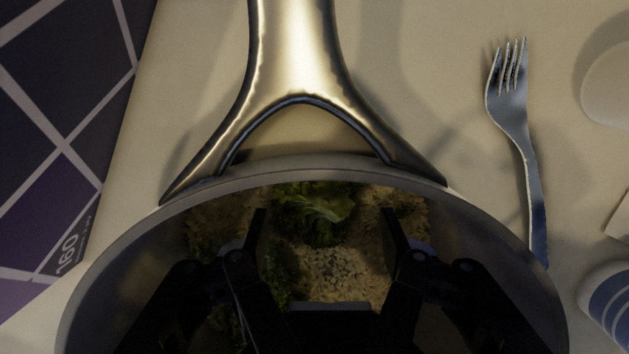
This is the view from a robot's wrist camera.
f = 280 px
distance from camera to the spot at pixel (607, 341) (mm) ... 271
farther item, the spot at pixel (524, 289) vs the fork located at (508, 112) ... fork located at (508, 112)
distance camera to the spot at pixel (456, 274) (mm) ... 119
more distant: the spot at pixel (178, 23) or the spot at pixel (590, 138) ... spot at pixel (590, 138)
the spot at pixel (393, 107) depth from viewpoint (mm) ... 197
the spot at pixel (550, 174) depth estimate (mm) ... 216
